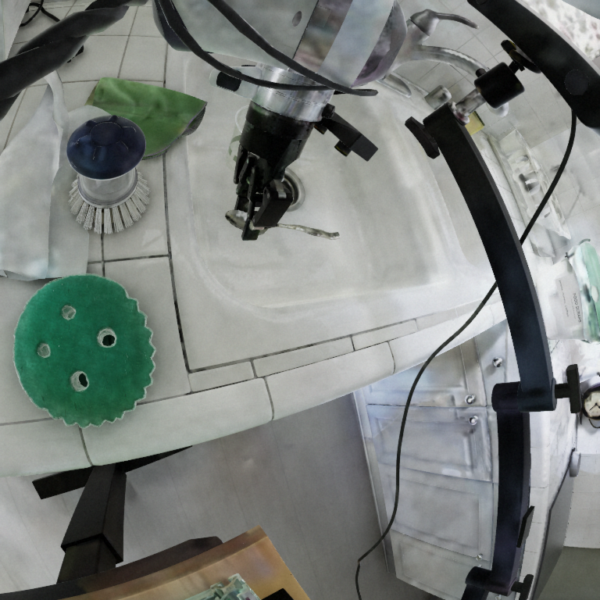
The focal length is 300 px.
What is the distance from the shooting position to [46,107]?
152 mm

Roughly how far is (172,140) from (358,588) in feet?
1.942

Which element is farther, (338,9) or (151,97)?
(151,97)

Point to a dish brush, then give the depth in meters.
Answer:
[105, 184], 0.166 meters

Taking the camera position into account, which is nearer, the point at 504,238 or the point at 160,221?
the point at 504,238

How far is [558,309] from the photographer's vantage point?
656 millimetres

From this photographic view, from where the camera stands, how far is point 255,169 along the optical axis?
0.321 metres

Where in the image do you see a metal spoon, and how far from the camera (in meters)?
(327, 234), 0.495 meters

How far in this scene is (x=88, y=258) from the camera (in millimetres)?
194

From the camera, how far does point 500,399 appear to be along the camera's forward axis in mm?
196

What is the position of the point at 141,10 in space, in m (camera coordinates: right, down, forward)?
(-0.243, -0.442, 0.259)

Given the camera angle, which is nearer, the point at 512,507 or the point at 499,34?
the point at 512,507

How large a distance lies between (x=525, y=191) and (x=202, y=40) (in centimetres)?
113.7

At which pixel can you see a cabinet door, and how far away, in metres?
[428,501], 1.019 metres

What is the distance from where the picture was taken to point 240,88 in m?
0.251

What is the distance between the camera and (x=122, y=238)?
21.2cm

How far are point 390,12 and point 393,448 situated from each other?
141.1 cm

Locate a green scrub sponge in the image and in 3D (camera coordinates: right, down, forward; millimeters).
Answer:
(64, 337), at (-144, 23, 144)

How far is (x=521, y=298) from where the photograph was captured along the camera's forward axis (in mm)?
170

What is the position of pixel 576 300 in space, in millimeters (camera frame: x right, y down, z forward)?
(782, 1, 597)

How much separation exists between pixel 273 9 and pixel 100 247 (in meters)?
0.210
